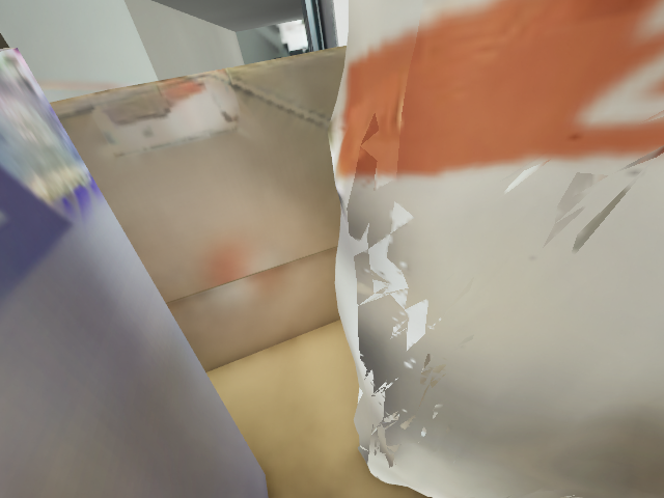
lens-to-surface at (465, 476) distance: 14.9 cm
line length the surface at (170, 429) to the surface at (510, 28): 14.3 cm
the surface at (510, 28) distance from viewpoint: 4.8 cm
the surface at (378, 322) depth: 11.0 cm
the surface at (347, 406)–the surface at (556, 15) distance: 27.0 cm
